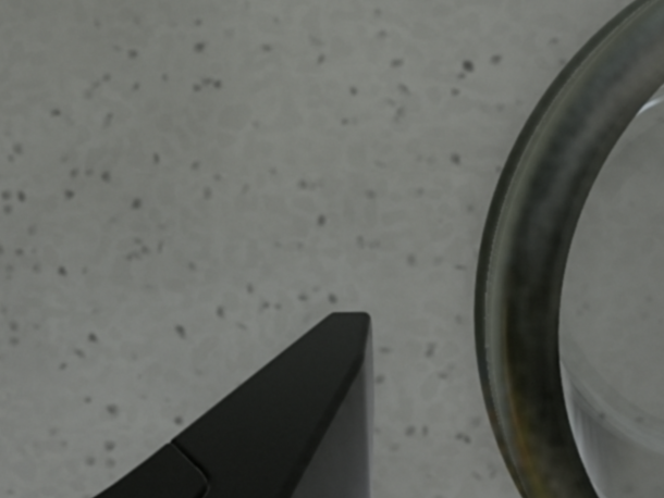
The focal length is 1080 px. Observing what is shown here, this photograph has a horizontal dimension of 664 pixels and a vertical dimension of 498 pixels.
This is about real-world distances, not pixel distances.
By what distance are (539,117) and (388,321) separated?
0.071 metres

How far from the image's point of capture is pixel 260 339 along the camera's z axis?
0.188 meters

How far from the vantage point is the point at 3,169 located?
189 millimetres

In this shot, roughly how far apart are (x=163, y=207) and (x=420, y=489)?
6.6cm

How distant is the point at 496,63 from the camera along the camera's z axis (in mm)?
180

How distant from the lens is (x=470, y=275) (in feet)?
0.603

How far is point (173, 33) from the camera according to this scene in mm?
184

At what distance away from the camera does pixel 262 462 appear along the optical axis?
0.073m

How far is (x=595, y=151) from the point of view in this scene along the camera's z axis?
0.109 m

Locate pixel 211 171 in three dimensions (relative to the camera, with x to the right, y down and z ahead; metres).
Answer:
(-0.021, -0.013, 0.186)

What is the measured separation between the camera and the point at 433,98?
18.2cm

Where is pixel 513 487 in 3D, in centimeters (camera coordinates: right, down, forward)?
(3.1, 4.1, 18.6)

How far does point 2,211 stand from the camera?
19.0 centimetres

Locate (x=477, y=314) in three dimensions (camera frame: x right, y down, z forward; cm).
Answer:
(1.7, 0.8, 12.5)

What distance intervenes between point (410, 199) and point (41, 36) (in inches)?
2.74

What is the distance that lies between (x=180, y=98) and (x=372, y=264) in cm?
4.4
